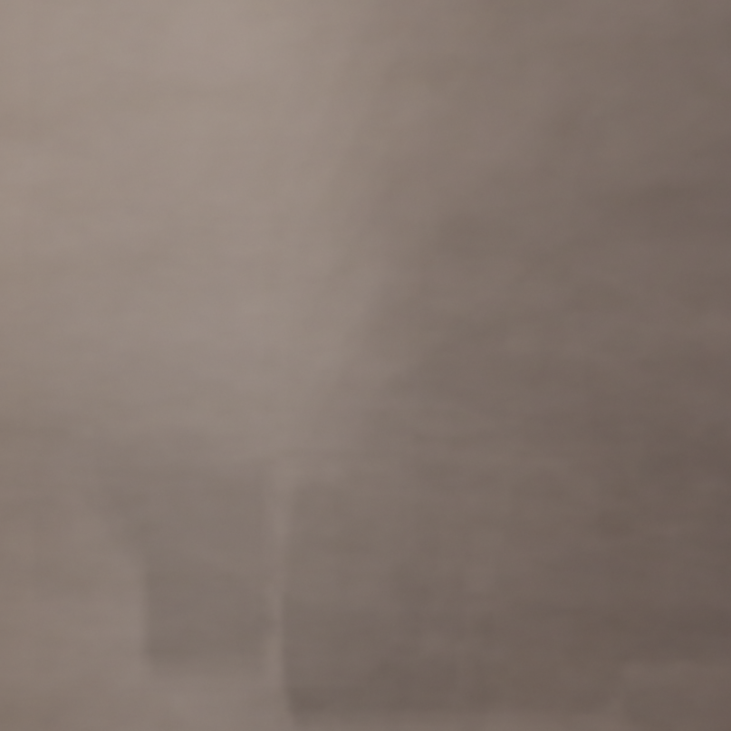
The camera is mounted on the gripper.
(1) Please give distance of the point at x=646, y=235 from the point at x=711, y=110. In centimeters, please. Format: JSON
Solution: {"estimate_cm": 1.8}
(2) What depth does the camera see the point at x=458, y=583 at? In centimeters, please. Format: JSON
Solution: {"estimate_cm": 11.4}
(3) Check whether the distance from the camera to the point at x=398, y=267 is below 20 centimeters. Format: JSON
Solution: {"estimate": true}
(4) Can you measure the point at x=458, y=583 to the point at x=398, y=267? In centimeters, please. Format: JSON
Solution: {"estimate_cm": 4.2}
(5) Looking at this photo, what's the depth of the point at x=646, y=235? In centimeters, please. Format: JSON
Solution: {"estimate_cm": 11.2}
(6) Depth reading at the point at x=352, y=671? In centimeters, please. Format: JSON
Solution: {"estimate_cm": 11.4}
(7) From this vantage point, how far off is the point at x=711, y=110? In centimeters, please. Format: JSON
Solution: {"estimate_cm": 11.2}
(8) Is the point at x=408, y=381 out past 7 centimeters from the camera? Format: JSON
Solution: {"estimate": true}
